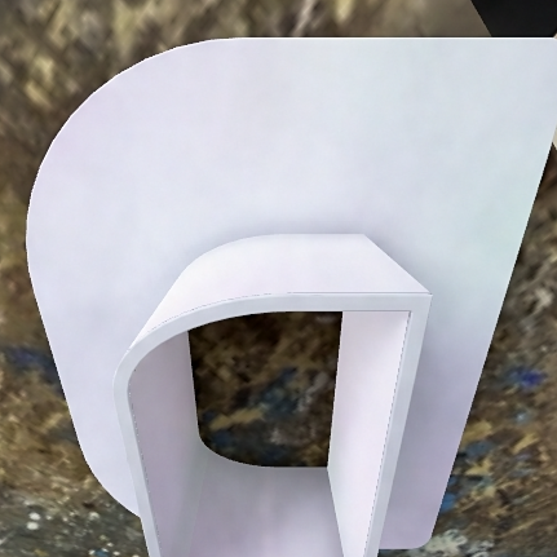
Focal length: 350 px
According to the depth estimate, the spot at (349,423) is 9.7 cm from the camera.
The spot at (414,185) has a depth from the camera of 9.4 cm.
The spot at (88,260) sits 9.8 cm from the camera.
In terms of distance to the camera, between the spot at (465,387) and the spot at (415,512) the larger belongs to the spot at (415,512).
